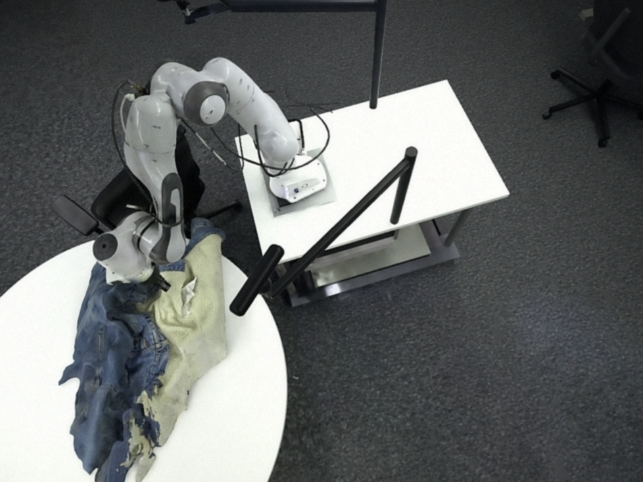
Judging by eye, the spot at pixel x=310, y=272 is 2.1 m from the camera.
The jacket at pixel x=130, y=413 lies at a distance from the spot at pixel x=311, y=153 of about 1.1 m.
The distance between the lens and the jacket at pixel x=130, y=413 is 1.2 m.
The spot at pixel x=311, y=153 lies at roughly 1.6 m from the camera.
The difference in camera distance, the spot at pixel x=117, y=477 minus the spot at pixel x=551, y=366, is -0.7 m.
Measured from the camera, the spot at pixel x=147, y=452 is 1.2 m away.
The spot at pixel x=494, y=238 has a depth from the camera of 2.2 m.
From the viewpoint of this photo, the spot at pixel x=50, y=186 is 2.6 m away.
